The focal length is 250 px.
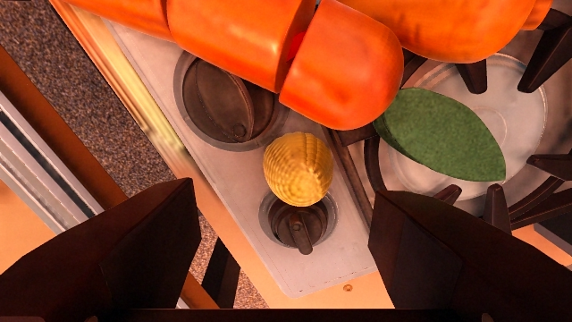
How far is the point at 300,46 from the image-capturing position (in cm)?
7.4

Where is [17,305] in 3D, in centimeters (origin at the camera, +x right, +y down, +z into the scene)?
(-3.3, 1.8, 3.1)

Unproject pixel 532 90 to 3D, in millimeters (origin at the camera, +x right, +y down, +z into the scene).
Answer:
(106, -30, 109)

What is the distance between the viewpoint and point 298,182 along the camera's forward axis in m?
0.107

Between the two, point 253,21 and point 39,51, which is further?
point 39,51

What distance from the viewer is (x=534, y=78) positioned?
10.7 cm

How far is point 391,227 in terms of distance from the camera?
0.063 m

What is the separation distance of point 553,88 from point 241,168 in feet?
0.541

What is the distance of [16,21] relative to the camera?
1.937 ft

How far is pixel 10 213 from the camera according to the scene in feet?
0.577

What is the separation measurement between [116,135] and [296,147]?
75.1cm

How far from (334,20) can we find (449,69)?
7.9 centimetres

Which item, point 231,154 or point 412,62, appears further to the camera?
point 231,154

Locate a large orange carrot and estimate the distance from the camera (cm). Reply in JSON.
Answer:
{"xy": [341, 66], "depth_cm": 7.3}

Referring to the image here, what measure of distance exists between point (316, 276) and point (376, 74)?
5.74 inches

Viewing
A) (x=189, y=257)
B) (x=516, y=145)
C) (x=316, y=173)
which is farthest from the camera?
(x=516, y=145)

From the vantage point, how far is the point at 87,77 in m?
0.638

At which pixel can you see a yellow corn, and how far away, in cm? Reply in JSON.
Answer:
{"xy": [300, 175], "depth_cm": 10.6}

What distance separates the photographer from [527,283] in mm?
34
